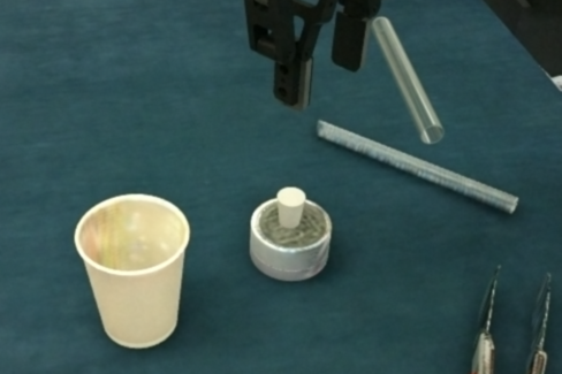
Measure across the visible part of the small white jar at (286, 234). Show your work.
True size: about 5.9 cm
Edge pixels: (251, 233), (330, 236)
Size in pixels = sqrt((330 - 251)^2 + (236 - 233)^2) = 79 px
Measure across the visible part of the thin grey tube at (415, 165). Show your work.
True size: about 18.3 cm
Edge pixels: (316, 126), (515, 206)
Size in pixels = sqrt((515 - 316)^2 + (206 - 126)^2) = 214 px
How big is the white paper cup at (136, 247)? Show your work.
True size: about 10.5 cm
Edge pixels: (119, 196), (167, 337)
Size in pixels = sqrt((167 - 119)^2 + (337 - 196)^2) = 149 px
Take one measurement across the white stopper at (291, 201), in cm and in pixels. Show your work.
True size: about 3.0 cm
Edge pixels: (291, 187), (291, 227)
Size in pixels = 227 - 187 = 40 px
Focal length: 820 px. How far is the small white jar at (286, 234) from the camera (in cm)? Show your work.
Depth = focal length * true size / size in pixels = 820 * 5.9 / 79 = 61.2 cm
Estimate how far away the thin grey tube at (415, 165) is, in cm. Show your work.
Depth = focal length * true size / size in pixels = 820 * 18.3 / 214 = 70.1 cm
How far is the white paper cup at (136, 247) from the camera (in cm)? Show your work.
Depth = focal length * true size / size in pixels = 820 * 10.5 / 149 = 57.8 cm
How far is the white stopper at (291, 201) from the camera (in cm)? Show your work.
Depth = focal length * true size / size in pixels = 820 * 3.0 / 40 = 61.5 cm
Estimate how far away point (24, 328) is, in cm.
59.3
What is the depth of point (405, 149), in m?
0.741
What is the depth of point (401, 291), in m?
0.614
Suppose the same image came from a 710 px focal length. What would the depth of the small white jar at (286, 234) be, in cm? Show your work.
Depth = focal length * true size / size in pixels = 710 * 5.9 / 79 = 53.0 cm
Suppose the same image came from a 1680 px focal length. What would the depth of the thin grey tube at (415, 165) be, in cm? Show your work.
Depth = focal length * true size / size in pixels = 1680 * 18.3 / 214 = 143.7 cm
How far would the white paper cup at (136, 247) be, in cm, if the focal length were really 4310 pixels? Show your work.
Depth = focal length * true size / size in pixels = 4310 * 10.5 / 149 = 303.7 cm
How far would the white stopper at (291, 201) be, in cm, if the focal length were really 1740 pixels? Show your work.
Depth = focal length * true size / size in pixels = 1740 * 3.0 / 40 = 130.5 cm
